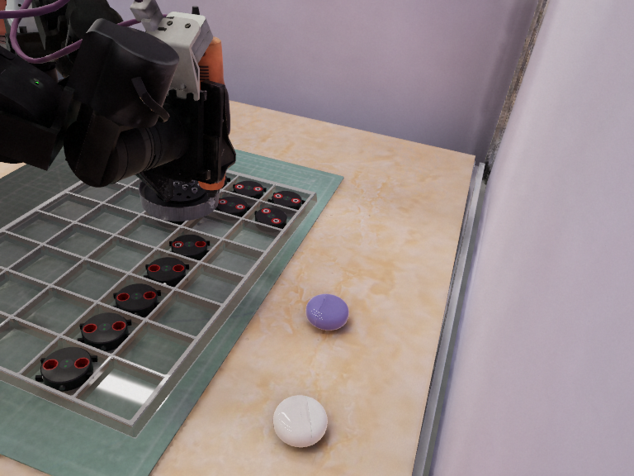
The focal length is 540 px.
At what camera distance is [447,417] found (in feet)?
1.794

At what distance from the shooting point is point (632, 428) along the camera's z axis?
0.414ft

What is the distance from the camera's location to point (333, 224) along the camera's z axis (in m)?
0.794

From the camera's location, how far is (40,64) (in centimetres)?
94.0

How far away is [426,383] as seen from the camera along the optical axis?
56.5 centimetres

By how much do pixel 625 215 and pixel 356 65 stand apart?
0.975 m

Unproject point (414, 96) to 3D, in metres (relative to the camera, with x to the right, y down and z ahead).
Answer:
(0.196, -0.284, 1.086)

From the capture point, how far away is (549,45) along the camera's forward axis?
658mm

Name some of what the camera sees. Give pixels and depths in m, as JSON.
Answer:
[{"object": "white charging case", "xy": [297, 430], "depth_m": 0.480}, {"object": "round black dish", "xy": [166, 212], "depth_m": 0.717}, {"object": "green mat", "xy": [109, 449], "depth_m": 0.467}]

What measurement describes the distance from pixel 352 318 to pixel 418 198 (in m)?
0.316

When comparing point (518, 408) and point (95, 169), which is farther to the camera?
point (95, 169)

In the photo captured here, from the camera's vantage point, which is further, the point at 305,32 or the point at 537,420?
the point at 305,32

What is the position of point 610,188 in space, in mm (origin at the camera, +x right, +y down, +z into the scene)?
(111, -19, 205)

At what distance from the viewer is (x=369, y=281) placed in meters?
0.694

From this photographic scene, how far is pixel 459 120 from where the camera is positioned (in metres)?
1.081

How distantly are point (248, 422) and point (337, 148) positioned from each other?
24.01 inches

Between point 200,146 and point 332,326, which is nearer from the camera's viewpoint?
point 200,146

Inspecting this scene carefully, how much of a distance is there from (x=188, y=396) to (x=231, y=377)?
4.7cm
